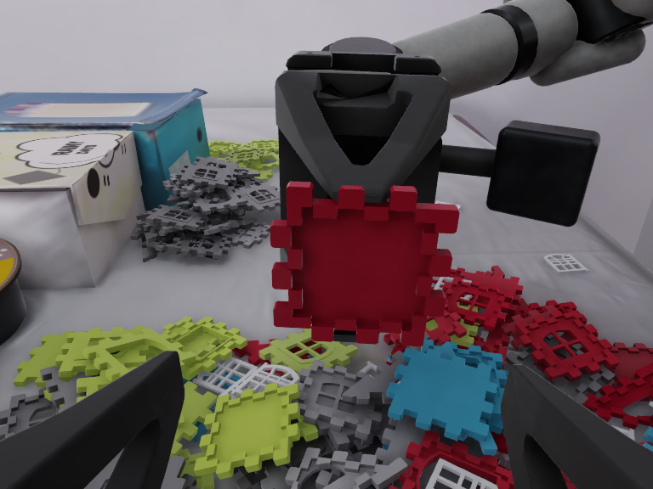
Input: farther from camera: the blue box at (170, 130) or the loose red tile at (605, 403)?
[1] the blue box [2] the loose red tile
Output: 1
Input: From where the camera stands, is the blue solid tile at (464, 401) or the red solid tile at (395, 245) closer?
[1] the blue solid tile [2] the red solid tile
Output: 2
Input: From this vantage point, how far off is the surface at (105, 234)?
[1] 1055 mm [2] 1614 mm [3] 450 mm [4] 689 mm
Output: 3
